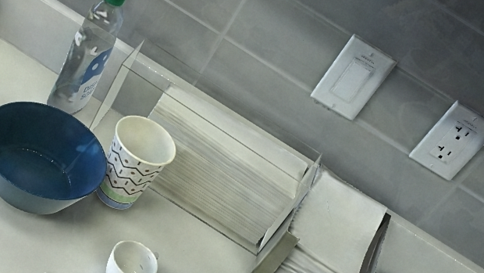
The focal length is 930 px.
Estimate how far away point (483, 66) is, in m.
1.223
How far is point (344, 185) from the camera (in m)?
1.364
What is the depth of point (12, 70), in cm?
139.9
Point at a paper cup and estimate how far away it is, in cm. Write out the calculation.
Position in the image: (137, 163)
Edge pixels: (123, 209), (151, 120)
Apparent span = sqrt((151 - 123)^2 + (209 - 120)^2) = 93 px
Actual span ≈ 13.1 cm
Distance from the camera = focal length * actual span / apparent span = 930 * 13.1 / 93 = 131.0 cm
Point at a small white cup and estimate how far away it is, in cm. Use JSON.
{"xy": [126, 264], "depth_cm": 124.0}
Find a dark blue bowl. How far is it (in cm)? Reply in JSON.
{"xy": [24, 170], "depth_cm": 127.9}
